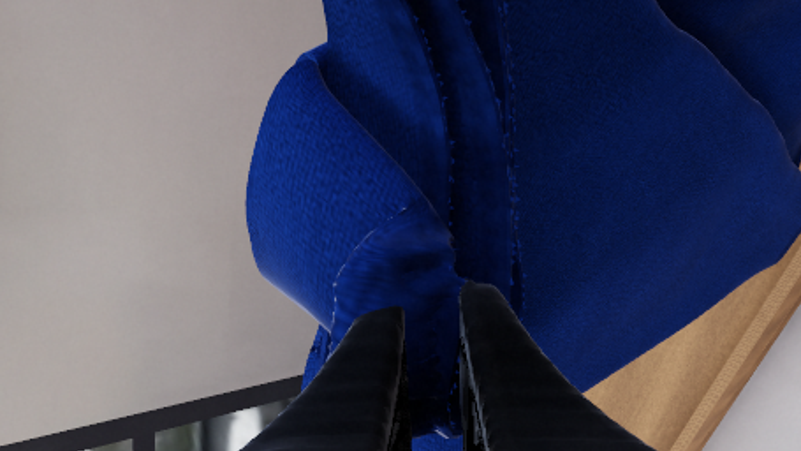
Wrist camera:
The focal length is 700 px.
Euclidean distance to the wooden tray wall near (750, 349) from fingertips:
33.0 cm
